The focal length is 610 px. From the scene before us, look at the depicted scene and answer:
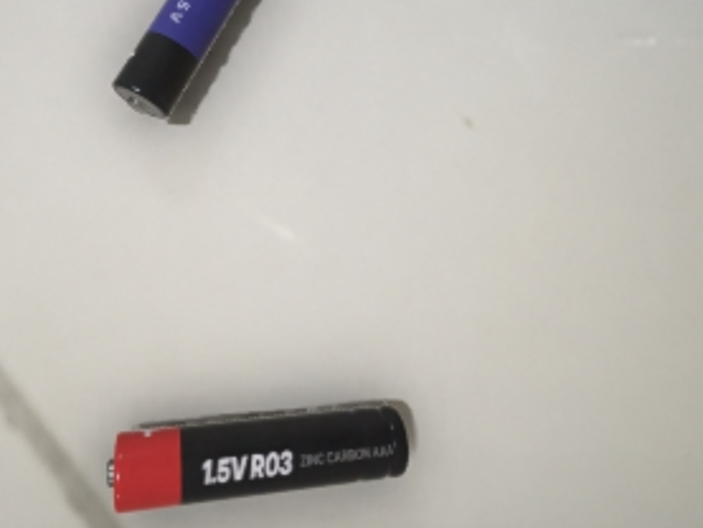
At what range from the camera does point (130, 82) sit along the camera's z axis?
8.8 cm

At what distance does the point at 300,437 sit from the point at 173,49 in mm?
61

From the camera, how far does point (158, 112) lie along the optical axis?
9.3 cm

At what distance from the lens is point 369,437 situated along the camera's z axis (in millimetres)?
97

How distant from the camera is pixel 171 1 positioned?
9.1 centimetres

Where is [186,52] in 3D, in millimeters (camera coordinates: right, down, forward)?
(-26, -33, 91)

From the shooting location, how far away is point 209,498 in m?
0.092

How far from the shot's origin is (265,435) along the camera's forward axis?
0.094 m

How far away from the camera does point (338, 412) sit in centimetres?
10.0

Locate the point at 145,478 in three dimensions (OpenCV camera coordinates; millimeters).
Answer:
(-28, 28, 87)

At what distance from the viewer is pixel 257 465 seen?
9.2cm

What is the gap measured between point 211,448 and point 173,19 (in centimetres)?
6.4

